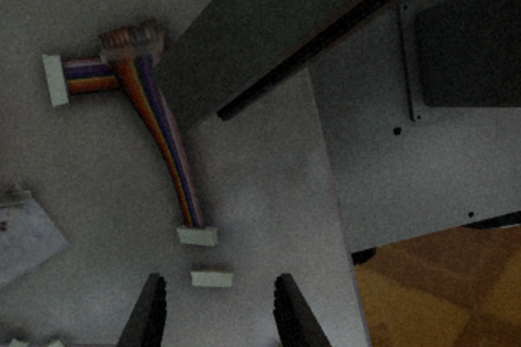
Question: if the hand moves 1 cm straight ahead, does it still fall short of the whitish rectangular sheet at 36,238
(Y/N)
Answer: Y.

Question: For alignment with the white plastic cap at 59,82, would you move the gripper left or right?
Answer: Left.

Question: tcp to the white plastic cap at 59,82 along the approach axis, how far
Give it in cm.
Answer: 2.3 cm.

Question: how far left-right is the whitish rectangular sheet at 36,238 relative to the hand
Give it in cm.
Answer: Left: 9.2 cm.

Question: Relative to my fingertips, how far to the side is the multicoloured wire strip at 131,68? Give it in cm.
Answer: Left: 3.9 cm.

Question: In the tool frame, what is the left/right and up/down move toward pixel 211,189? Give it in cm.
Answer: Left: 0.4 cm, up: 4.2 cm.

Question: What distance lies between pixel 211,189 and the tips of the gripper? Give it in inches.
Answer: 2.0 in.

